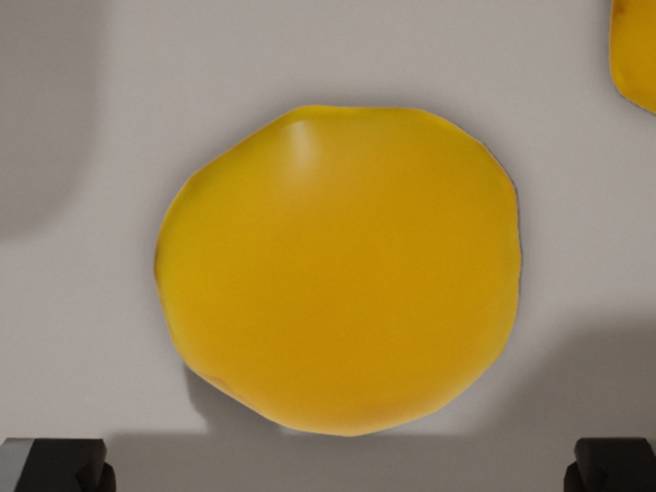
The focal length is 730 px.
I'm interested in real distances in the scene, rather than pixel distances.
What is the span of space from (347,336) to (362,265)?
0.02 meters

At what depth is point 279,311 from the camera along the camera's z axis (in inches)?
5.25

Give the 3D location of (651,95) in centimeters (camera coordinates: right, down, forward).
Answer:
(5.2, -2.4, 11.7)

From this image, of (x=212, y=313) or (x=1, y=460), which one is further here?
(x=212, y=313)

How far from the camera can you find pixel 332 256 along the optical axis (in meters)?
0.13

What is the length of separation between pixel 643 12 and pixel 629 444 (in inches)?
2.57

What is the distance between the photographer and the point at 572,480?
119mm

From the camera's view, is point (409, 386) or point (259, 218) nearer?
point (259, 218)

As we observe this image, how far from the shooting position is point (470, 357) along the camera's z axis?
14.7 centimetres

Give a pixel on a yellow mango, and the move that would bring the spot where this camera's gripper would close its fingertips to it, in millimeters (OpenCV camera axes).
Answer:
[328, 239], offset (-2, -35, 4)

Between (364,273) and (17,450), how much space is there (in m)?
0.06

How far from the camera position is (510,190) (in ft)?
0.43

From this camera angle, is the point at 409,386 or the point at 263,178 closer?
the point at 263,178

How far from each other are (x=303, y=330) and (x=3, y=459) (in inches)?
2.12

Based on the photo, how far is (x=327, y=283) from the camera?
12.9cm

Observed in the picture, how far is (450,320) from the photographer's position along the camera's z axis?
13.7cm

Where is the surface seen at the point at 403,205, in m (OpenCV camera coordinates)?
(0.013, -0.007, 0.124)

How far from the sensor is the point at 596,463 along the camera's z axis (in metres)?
0.11
